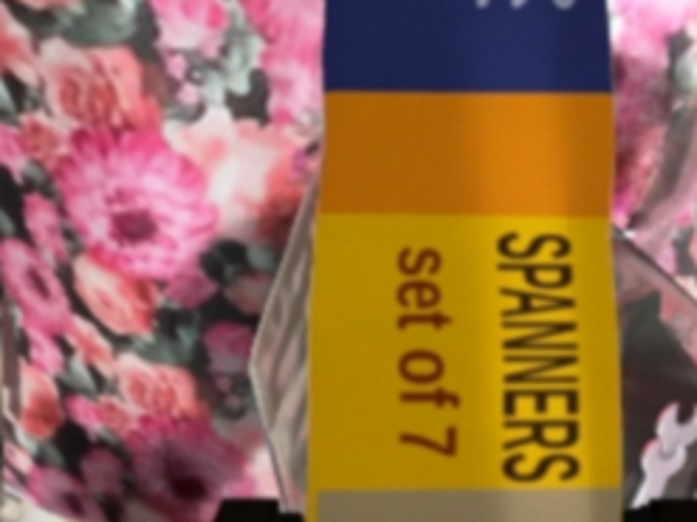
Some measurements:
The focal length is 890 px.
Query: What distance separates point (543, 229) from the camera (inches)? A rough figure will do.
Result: around 4 in
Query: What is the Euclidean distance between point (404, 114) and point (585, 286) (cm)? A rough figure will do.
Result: around 3 cm
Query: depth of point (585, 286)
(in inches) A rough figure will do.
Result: around 4 in
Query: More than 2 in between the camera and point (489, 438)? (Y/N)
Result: Y
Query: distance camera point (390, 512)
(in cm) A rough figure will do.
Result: around 10 cm
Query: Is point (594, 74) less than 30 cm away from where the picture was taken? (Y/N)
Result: Y
